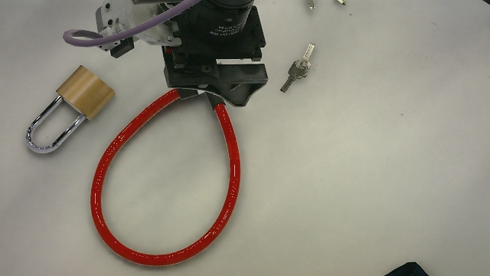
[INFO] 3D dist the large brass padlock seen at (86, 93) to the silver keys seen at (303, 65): 260 mm
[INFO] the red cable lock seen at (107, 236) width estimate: 196 mm
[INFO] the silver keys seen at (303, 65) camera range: 1121 mm
